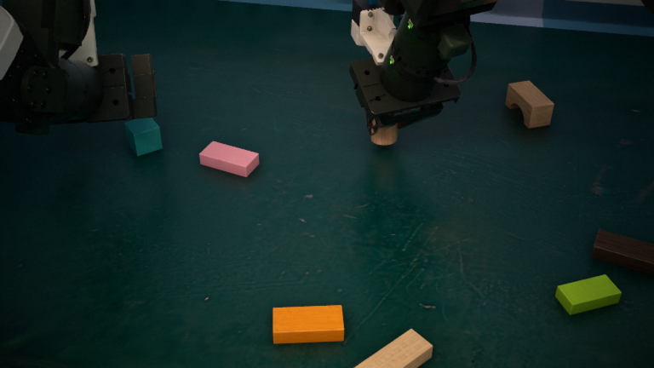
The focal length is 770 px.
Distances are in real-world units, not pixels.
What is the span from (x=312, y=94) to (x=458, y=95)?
23.9 cm

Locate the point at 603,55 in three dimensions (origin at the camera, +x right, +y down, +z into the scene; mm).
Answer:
(378, -175, 1047)

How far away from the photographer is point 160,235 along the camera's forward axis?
0.74m

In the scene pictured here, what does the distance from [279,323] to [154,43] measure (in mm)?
576

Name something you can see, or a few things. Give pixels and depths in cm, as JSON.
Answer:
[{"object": "pink block", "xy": [233, 158], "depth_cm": 81.8}, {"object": "teal block", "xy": [147, 137], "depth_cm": 83.9}, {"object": "green block", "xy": [587, 288], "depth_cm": 66.3}, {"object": "dark brown wood block", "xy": [623, 249], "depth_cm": 70.3}, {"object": "natural wood arch block", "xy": [534, 103], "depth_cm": 88.4}, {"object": "orange wood block", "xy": [290, 331], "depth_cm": 62.0}]

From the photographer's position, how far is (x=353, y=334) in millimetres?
637

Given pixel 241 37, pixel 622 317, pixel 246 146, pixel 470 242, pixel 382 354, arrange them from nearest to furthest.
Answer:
pixel 382 354, pixel 622 317, pixel 470 242, pixel 246 146, pixel 241 37

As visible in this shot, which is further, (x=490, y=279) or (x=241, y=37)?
(x=241, y=37)

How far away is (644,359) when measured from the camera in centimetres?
61.8

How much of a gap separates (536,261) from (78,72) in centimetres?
45.2

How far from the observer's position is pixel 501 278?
2.269 ft

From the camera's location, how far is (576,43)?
3.537 ft

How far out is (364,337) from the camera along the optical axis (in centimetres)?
63.4

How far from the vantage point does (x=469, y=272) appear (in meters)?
0.70

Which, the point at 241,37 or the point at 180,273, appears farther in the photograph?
the point at 241,37

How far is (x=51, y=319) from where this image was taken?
2.128 ft

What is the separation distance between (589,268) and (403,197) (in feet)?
0.64

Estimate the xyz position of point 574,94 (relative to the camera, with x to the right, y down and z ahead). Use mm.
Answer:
(311, -113, 962)
